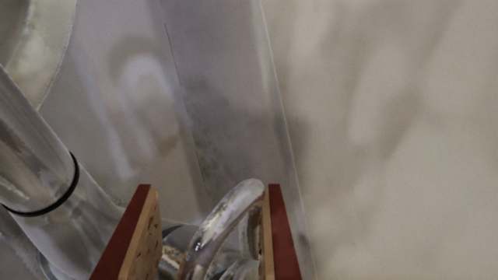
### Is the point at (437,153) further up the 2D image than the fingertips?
Yes.

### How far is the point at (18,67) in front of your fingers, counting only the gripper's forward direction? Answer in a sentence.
Counting only the direction the gripper points, the point at (18,67) is ahead of the jaw tips by 10.8 cm.

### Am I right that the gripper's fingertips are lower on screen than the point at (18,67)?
Yes.

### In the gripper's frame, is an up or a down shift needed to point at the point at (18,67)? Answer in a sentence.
To aim directly at the point at (18,67), the end effector must shift, in its own frame, up.

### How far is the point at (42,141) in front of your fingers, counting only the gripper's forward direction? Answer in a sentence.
Counting only the direction the gripper points, the point at (42,141) is ahead of the jaw tips by 1.3 cm.

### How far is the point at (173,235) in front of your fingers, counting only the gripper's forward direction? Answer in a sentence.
Counting only the direction the gripper points, the point at (173,235) is ahead of the jaw tips by 3.2 cm.

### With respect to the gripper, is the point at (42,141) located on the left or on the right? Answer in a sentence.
Compared with the jaws, the point at (42,141) is off to the left.

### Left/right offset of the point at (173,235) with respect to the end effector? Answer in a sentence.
The lateral offset of the point at (173,235) from the gripper fingertips is 1.8 cm to the left.

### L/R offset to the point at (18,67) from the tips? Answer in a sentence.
Taken left-right from the claw, the point at (18,67) is located 10.3 cm to the left.

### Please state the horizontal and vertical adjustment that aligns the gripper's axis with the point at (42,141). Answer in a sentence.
To center the point at (42,141) on the tool axis, the gripper moves 5.2 cm to the left and 2.0 cm up.

